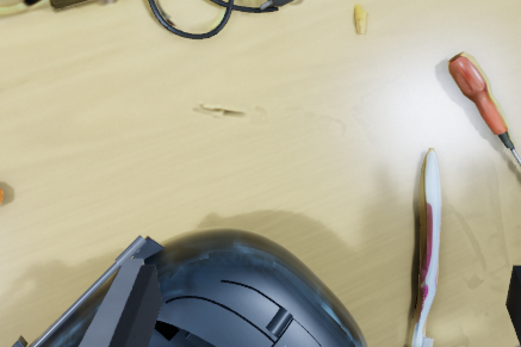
Question: Forward gap along the tool axis between gripper tips and the long screwdriver located at (x=496, y=121) (cm)?
Answer: That'd be 36.4 cm.

Question: Which direction and how far sideways to align the fingertips with the long screwdriver located at (x=496, y=121) (cm)?
Answer: Looks like 14.7 cm to the right.

Question: If the hand keeps moving straight where it points, how far until the fingertips are level with the spot at (x=261, y=160) (cm)?
Answer: Around 30.7 cm forward.

Question: Compared with the jaws, is the spot at (x=261, y=160) on the left or the right?
Answer: I'm going with left.

